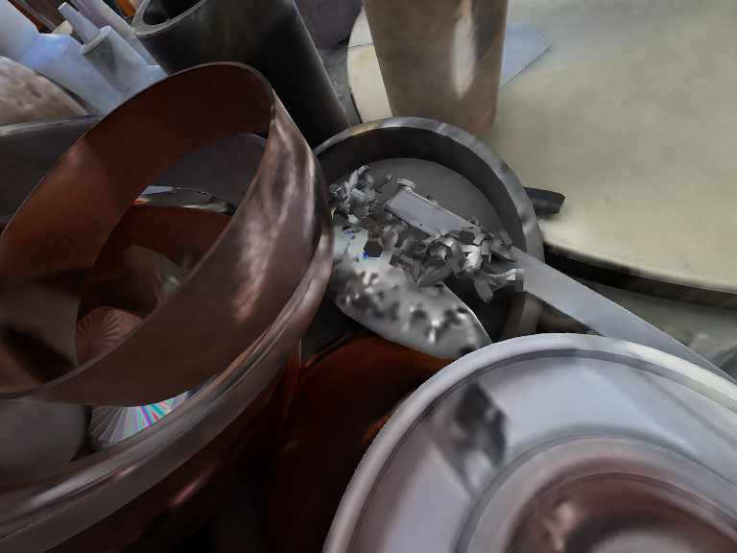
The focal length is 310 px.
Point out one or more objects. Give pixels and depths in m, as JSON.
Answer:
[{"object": "copper-coloured ring", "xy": [35, 313], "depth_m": 0.083}]

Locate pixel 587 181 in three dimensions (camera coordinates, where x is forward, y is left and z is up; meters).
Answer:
(0.111, -0.080, 0.034)

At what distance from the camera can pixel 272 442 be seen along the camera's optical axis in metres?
0.078

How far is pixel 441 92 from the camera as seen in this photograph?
4.11 inches

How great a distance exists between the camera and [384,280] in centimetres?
9.1

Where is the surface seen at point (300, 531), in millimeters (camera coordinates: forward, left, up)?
(64, 14, -53)

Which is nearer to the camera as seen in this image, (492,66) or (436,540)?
(436,540)

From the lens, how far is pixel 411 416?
0.189 ft

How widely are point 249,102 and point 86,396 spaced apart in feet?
0.261

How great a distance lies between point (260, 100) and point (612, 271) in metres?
0.118

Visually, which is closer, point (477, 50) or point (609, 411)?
point (609, 411)

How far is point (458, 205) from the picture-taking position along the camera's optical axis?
0.109 m

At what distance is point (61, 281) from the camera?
0.092 m

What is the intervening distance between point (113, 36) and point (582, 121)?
20.3 cm

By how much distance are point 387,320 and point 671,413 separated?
0.063m

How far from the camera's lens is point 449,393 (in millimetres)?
62

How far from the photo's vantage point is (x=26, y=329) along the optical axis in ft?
0.257

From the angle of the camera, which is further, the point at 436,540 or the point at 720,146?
the point at 720,146
